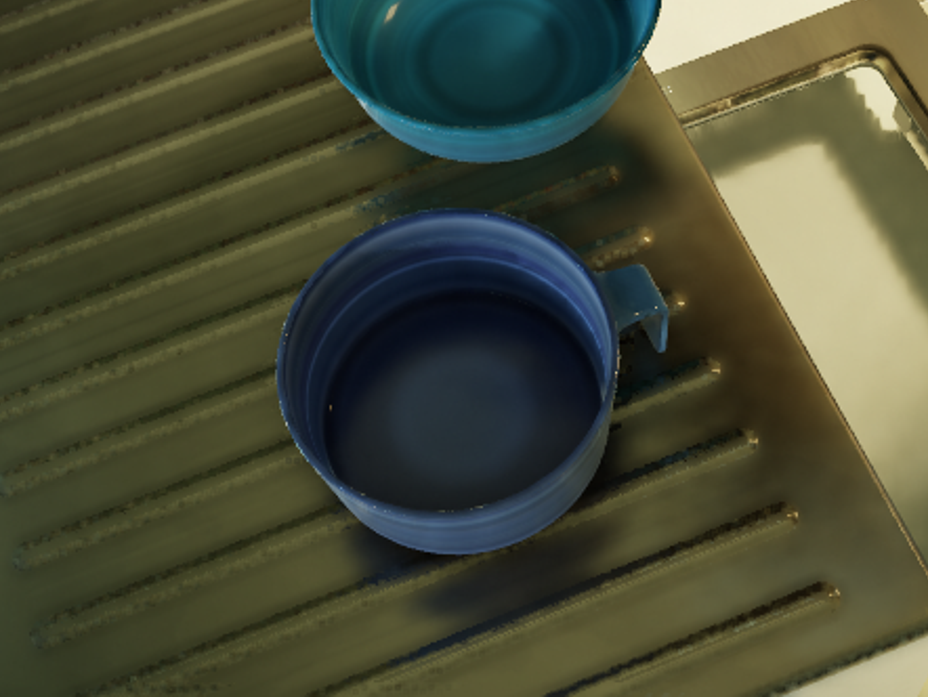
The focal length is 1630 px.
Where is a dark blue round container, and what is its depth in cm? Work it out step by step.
Location: (513, 368)
Endpoints: (305, 283), (604, 452)
Apparent size = √((604 - 305)² + (452 - 283)²) = 343 px
Actual size ≈ 11.1 cm
Distance from the camera = focal length × actual size / apparent size = 1630 × 11.1 / 343 = 52.7 cm
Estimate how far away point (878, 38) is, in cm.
82.6
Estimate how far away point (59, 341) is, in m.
0.589
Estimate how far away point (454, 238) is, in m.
0.545
